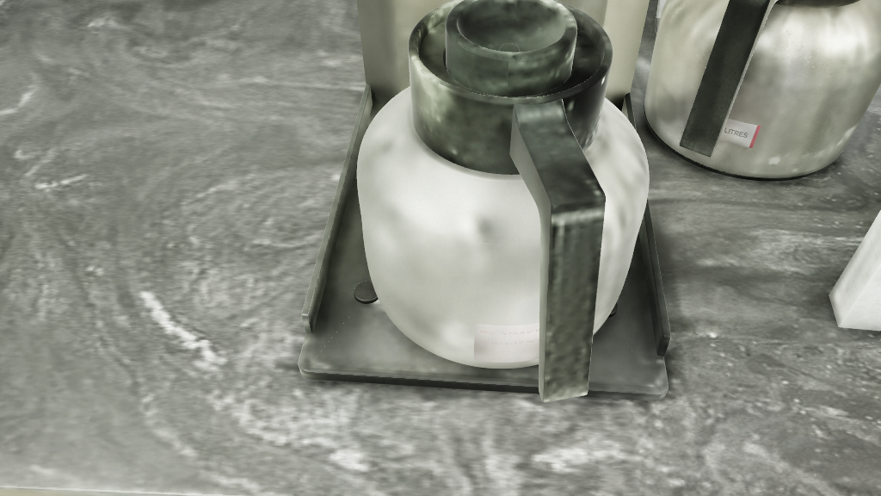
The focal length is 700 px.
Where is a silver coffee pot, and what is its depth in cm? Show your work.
Position in the image: (469, 283)
Opposite edges: (363, 138), (639, 231)
Size in the image = √((639 - 363)² + (231 - 138)²) = 291 px
Real size ≈ 15.4 cm
Distance from the camera = focal length · real size / size in the image = 700 · 15.4 / 291 = 37.0 cm
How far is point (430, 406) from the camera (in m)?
0.403
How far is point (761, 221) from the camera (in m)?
0.504
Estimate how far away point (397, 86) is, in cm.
54.1
